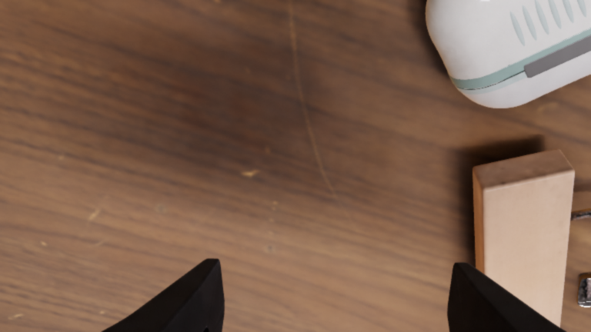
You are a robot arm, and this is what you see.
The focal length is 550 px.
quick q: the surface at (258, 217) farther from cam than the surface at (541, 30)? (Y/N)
Y
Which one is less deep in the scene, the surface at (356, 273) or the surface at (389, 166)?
surface at (389, 166)
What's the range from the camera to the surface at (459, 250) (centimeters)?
21.3
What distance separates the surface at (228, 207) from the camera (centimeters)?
20.8
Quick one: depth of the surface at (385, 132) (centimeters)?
18.4
